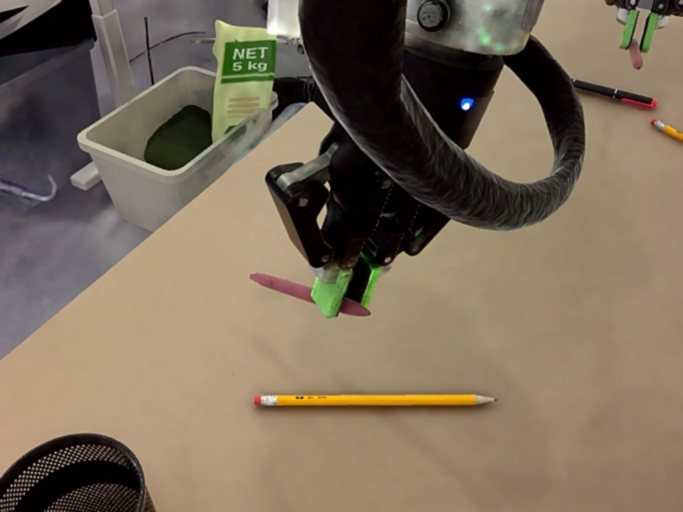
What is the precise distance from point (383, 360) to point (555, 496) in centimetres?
16.1

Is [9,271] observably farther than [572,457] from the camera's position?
Yes

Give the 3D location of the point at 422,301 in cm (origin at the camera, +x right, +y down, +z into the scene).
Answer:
(7.1, 4.0, 60.7)

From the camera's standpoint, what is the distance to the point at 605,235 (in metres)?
0.670

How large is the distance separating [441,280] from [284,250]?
0.489 ft

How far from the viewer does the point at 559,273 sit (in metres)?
0.632

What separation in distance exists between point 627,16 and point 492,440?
489mm

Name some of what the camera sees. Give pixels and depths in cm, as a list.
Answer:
- dusty pink pen [271,282]: 49.2 cm
- black mesh pen holder [48,484]: 41.4 cm
- yellow pencil [261,400]: 52.5 cm
- black marker [590,87]: 85.5 cm

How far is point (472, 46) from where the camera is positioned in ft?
0.984

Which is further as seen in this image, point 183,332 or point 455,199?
point 183,332

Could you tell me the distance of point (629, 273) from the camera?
2.072 ft

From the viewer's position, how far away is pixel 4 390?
540mm

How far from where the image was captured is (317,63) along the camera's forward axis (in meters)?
0.158

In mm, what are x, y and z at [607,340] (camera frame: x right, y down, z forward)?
(219, 69, 575)

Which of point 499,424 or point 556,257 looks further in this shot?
point 556,257

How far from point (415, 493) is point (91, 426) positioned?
242mm

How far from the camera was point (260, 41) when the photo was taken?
6.319 ft

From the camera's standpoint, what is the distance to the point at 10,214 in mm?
2085
